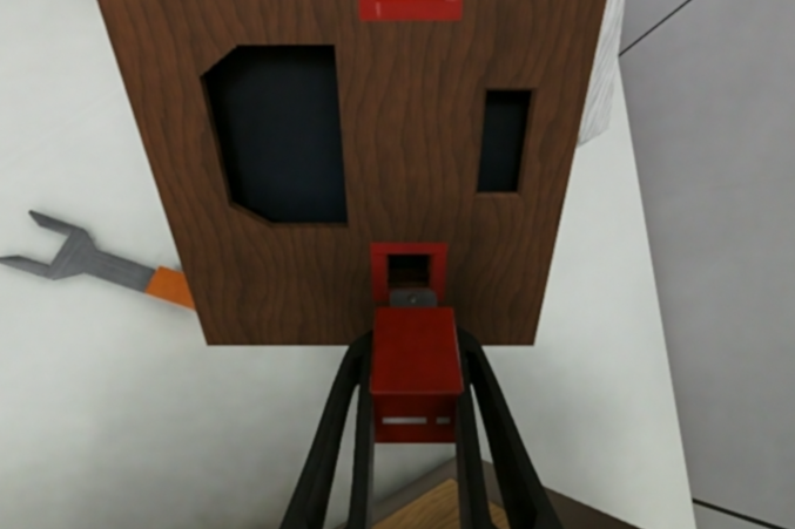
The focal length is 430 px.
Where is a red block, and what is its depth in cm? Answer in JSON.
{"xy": [424, 358], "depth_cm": 10.7}
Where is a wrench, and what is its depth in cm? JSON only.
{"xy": [82, 253], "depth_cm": 23.4}
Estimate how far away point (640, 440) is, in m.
0.314
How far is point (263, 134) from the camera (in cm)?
14.1
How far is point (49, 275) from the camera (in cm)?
22.7
